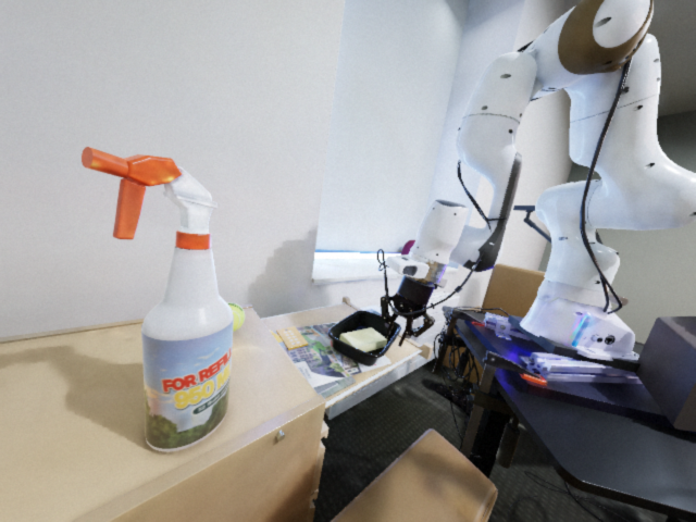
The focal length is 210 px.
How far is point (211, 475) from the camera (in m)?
0.231
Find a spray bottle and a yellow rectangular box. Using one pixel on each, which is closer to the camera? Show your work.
Spray bottle: at (186, 334), depth ≈ 21.2 cm
Yellow rectangular box: at (293, 335), depth ≈ 54.2 cm
Comparison: 21.2 < 54.2
Closer: spray bottle
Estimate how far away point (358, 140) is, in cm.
124.5
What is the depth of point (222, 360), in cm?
24.8
